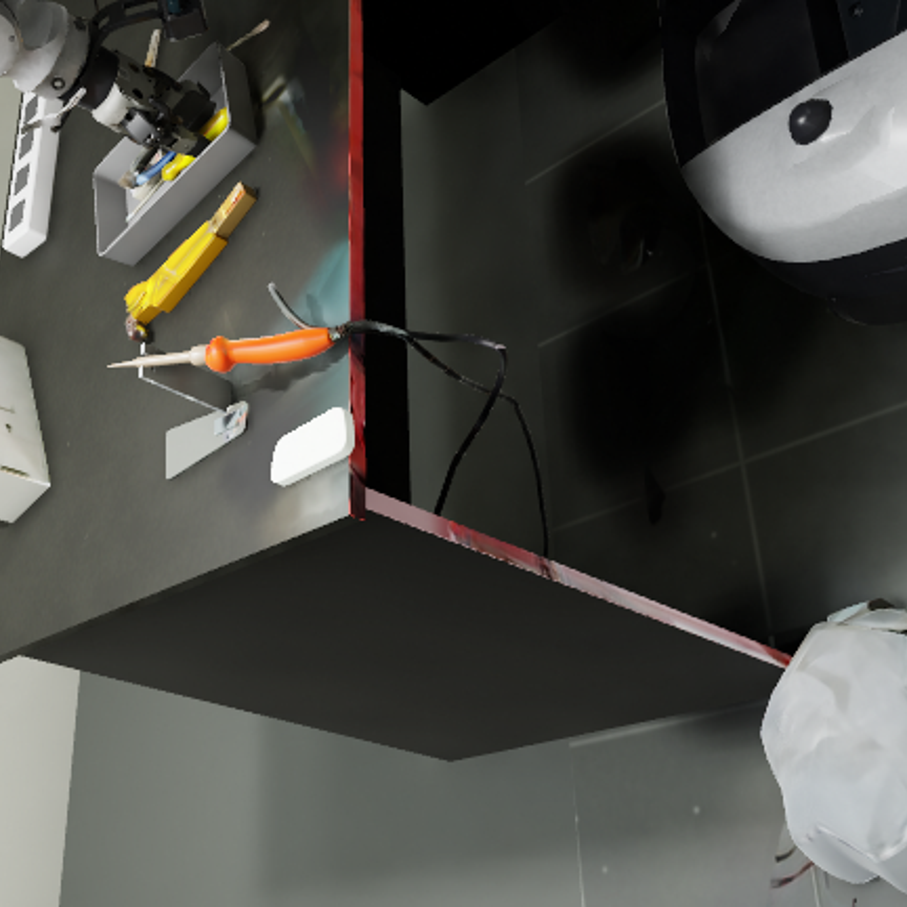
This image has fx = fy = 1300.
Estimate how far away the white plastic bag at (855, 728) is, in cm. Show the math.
True size: about 27.3 cm
Opposite edges: (823, 623), (905, 892)
Size in the image = sqrt((905 - 823)^2 + (892 - 623)^2) = 281 px
Depth = focal length * true size / size in the image = 1300 * 27.3 / 281 = 126.3 cm
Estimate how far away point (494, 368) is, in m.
2.038
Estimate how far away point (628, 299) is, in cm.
187.4
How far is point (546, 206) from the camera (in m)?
2.062
